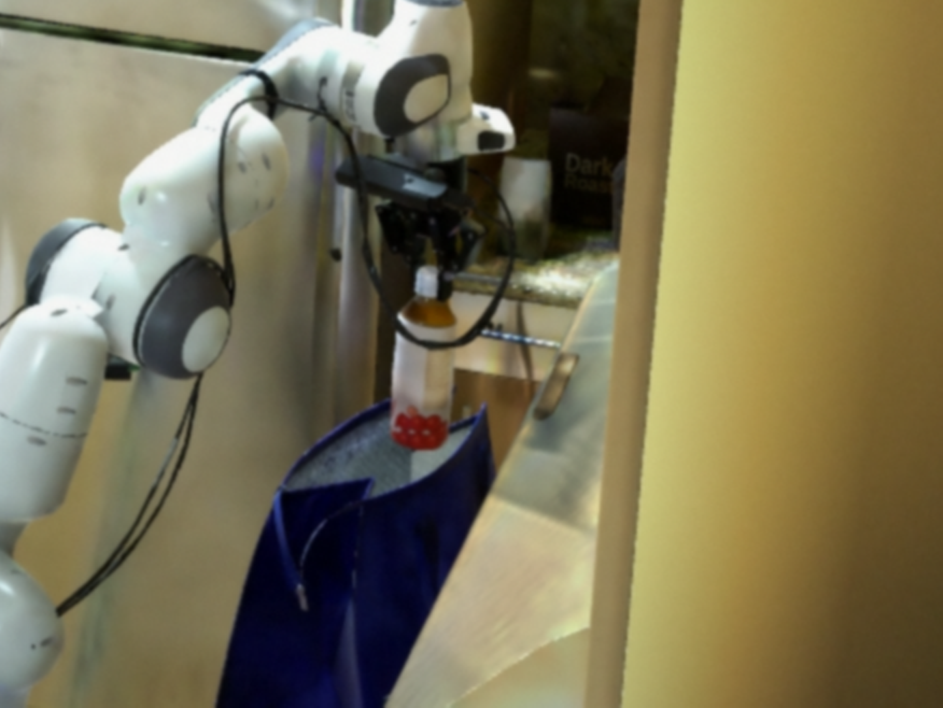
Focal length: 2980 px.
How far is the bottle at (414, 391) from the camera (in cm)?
333.4
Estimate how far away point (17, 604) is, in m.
2.78
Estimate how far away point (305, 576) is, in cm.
338.7
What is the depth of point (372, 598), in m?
3.30
